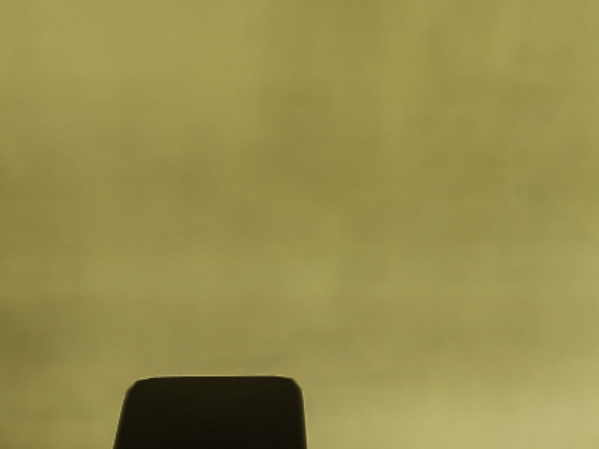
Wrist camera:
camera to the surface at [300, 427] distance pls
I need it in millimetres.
82
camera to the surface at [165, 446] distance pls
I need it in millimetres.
80
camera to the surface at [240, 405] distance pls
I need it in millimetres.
85
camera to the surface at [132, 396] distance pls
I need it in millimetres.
86
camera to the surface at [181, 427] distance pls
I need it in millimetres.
82
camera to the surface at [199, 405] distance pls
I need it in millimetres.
85
